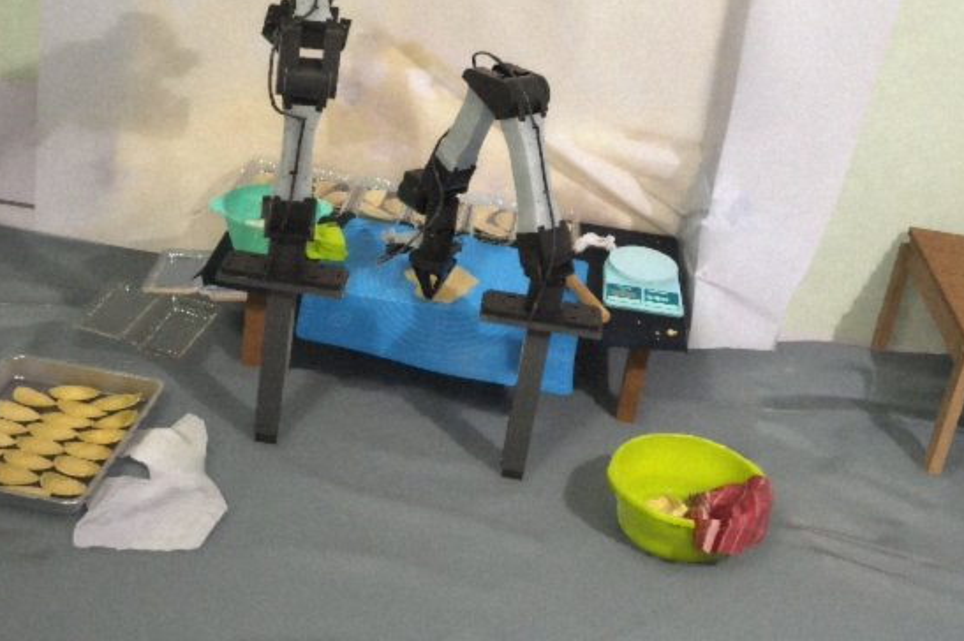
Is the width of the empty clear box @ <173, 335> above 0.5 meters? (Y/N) N
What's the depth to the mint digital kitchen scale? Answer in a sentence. Relative to the camera, the mint digital kitchen scale sits at a depth of 2.60 meters.
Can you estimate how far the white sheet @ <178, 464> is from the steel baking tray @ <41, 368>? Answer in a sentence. The segment joining the steel baking tray @ <41, 368> and the white sheet @ <178, 464> has a length of 0.36 meters.
